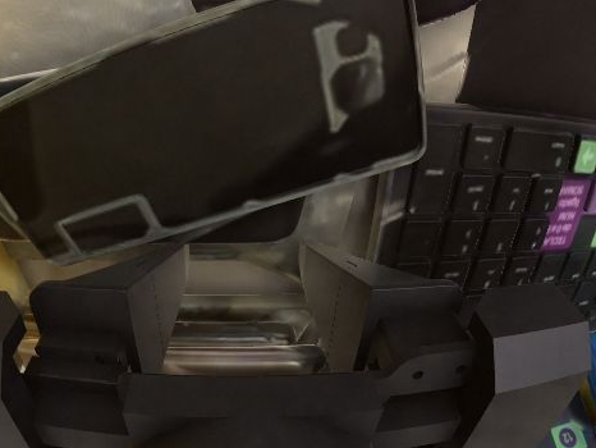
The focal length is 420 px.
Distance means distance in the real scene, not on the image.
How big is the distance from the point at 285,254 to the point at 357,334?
71mm

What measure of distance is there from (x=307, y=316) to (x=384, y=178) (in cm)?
8.6

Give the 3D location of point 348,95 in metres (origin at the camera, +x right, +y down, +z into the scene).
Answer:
(0.016, -0.038, 0.121)

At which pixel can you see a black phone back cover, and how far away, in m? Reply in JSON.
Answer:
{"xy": [104, 151], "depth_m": 0.117}

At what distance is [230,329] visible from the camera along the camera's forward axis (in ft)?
0.634

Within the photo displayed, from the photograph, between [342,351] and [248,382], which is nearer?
[248,382]

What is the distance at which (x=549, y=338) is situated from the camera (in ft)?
0.296

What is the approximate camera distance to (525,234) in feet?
0.549

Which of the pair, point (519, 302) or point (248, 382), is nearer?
point (248, 382)

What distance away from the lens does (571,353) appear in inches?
3.54

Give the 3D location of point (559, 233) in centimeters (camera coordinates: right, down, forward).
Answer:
(12.4, 0.6, 17.4)

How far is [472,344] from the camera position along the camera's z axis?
96mm

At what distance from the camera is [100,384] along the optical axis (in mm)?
94

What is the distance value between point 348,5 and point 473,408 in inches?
4.26

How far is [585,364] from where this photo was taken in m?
0.090

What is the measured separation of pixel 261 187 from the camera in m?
0.137

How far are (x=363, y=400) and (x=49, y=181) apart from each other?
0.112m
